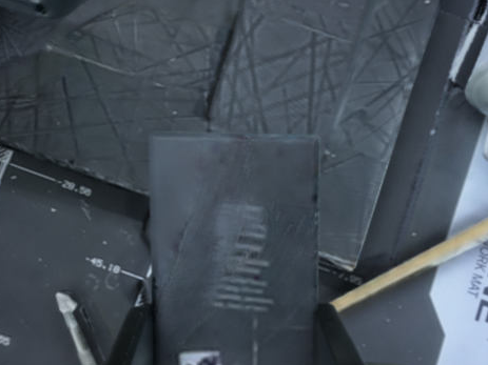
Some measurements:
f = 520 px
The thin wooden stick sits 21.3 centimeters from the camera.
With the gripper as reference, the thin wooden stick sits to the right.
